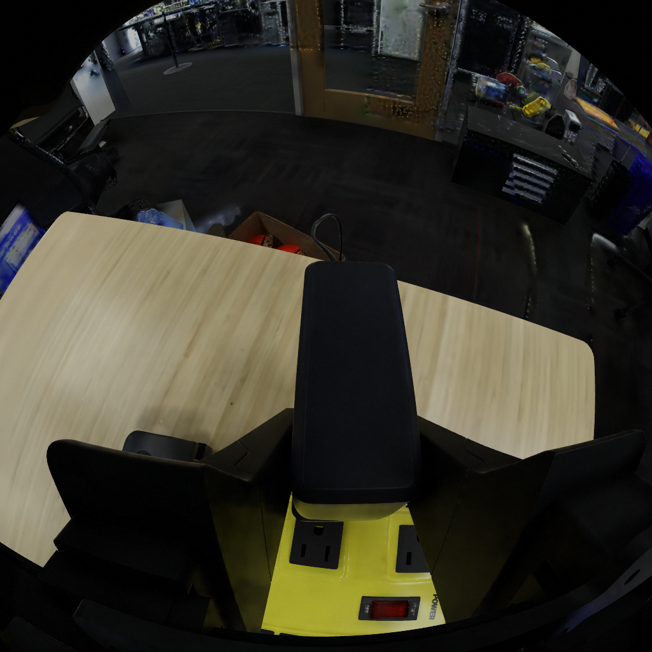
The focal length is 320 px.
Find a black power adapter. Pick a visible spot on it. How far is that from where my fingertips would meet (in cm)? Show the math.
Where the fingertips would meet: at (338, 423), depth ≈ 10.8 cm
Black power adapter: at (335, 441), depth ≈ 6.8 cm
Forward = object depth - fingertip depth = 6.8 - 10.8 = -4.0 cm
Right of the fingertips ≈ -0.2 cm
Down from the fingertips ≈ -0.8 cm
Distance = √(forward² + right² + down²) = √((-4.0)² + (-0.2)² + (-0.8)²) = 4.1 cm
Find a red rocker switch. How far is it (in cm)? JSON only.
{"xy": [398, 609], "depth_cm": 12.3}
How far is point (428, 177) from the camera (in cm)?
159.5
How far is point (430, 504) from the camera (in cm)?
7.0
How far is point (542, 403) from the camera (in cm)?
21.6
